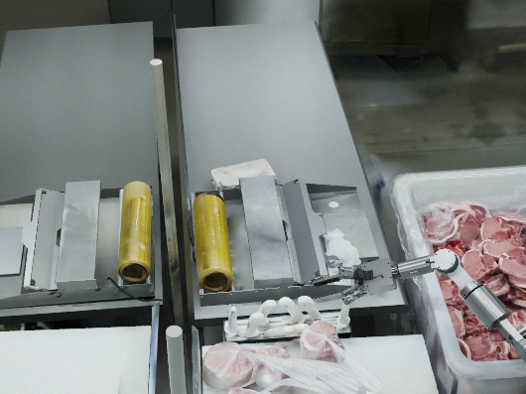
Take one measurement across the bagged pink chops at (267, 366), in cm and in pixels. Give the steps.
Physical span ≈ 29.2 cm
Edges: (202, 366), (308, 366)
Apparent span = 308 − 202 = 106 px
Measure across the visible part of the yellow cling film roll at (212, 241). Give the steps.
Physical span ≈ 10.2 cm
Edges: (195, 243), (229, 241)
Apparent span = √((229 − 195)² + (243 − 241)²) = 34 px
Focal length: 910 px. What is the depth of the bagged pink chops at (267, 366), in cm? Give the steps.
Distance from the camera = focal length × physical span ÷ apparent span = 910 × 29.2 ÷ 106 = 250.7 cm
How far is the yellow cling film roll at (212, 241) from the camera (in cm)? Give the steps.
Distance from the camera = focal length × physical span ÷ apparent span = 910 × 10.2 ÷ 34 = 273.0 cm
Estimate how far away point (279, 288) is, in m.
2.677
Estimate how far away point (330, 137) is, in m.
3.336
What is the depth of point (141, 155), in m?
3.298
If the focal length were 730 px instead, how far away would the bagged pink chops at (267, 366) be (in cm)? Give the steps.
Distance from the camera = focal length × physical span ÷ apparent span = 730 × 29.2 ÷ 106 = 201.1 cm
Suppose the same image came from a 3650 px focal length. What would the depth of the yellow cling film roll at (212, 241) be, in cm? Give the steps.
Distance from the camera = focal length × physical span ÷ apparent span = 3650 × 10.2 ÷ 34 = 1095.0 cm
